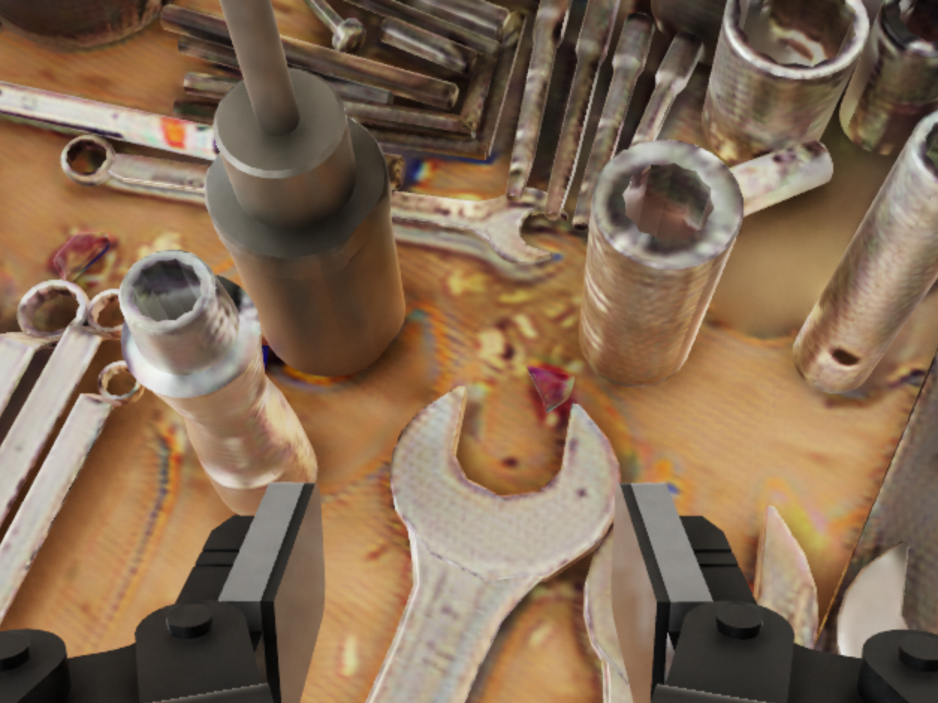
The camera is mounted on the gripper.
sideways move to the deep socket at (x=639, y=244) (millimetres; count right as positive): +34
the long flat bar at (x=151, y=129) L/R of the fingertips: left
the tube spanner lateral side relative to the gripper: right
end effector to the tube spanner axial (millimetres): 80
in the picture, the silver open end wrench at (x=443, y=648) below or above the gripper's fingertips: below
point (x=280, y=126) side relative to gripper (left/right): left
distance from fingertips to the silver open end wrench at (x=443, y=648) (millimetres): 93
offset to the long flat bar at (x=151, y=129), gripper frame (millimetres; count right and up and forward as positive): [-84, +40, +165]
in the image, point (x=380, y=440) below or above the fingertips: above
